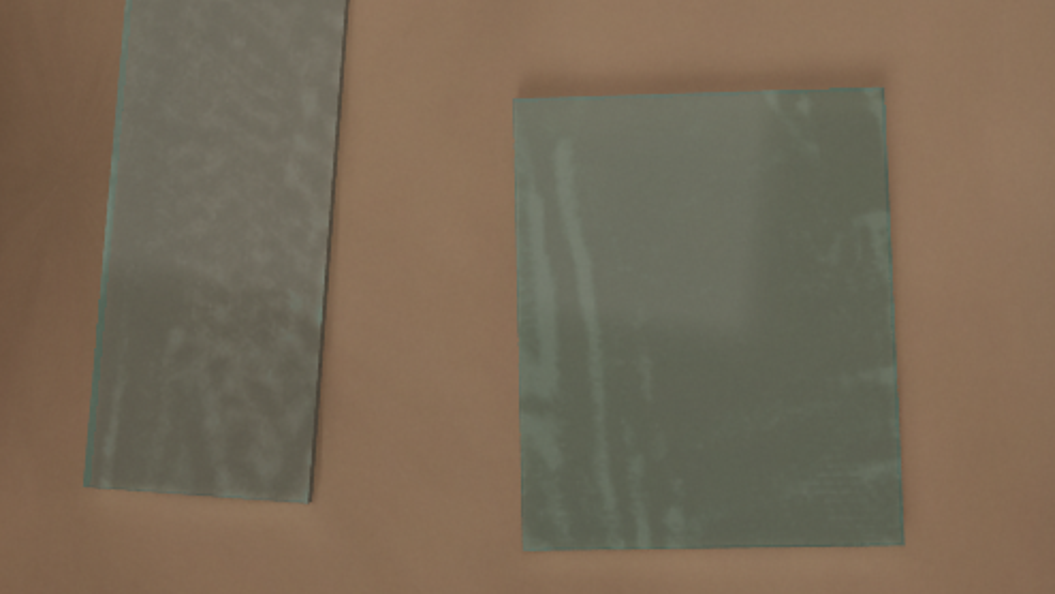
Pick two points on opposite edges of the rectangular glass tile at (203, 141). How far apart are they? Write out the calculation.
Real size: about 2.8 cm
Endpoints: (113, 135), (337, 152)
Size in pixels = sqrt((337 - 113)^2 + (152 - 135)^2) = 225 px
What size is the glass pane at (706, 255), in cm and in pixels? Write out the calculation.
Real size: about 5.4 cm
Endpoints: (703, 91), (713, 549)
Size in pixels = sqrt((713 - 703)^2 + (549 - 91)^2) = 458 px
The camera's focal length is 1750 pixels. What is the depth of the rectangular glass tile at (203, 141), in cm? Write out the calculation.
Depth = focal length * real size / size in pixels = 1750 * 2.8 / 225 = 21.8 cm
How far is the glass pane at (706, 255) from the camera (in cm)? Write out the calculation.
Depth = focal length * real size / size in pixels = 1750 * 5.4 / 458 = 20.6 cm
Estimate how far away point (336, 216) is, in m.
0.21
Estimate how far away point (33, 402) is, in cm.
21.4
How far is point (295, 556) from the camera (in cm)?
21.0
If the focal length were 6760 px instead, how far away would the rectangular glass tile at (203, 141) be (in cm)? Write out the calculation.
Depth = focal length * real size / size in pixels = 6760 * 2.8 / 225 = 84.1 cm
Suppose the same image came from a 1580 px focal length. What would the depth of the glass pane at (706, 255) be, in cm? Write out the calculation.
Depth = focal length * real size / size in pixels = 1580 * 5.4 / 458 = 18.6 cm
